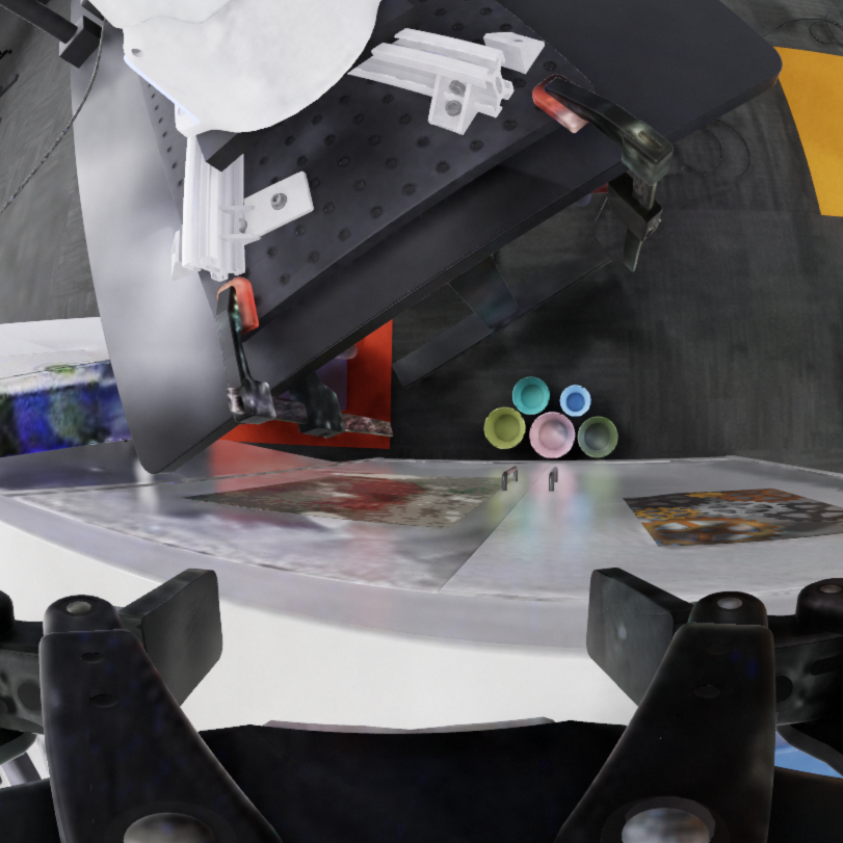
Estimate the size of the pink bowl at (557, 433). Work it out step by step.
True size ≈ 10.9 cm
Opposite edges: (551, 411), (551, 458)
Apparent size = 458 - 411 = 47 px
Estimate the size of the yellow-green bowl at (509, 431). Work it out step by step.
True size ≈ 9.9 cm
Opposite edges: (504, 407), (504, 449)
Apparent size = 449 - 407 = 42 px
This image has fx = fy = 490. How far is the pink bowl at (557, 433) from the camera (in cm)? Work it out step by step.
Depth = focal length · true size / apparent size = 490 · 10.9 / 47 = 113.6 cm
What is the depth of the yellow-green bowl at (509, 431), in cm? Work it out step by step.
Depth = focal length · true size / apparent size = 490 · 9.9 / 42 = 115.5 cm
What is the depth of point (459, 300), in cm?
125.0
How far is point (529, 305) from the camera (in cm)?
109.6
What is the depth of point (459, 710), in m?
0.144
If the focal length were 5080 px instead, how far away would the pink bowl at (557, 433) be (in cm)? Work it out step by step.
Depth = focal length · true size / apparent size = 5080 · 10.9 / 47 = 1178.1 cm
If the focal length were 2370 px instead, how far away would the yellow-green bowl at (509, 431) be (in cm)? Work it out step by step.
Depth = focal length · true size / apparent size = 2370 · 9.9 / 42 = 558.6 cm
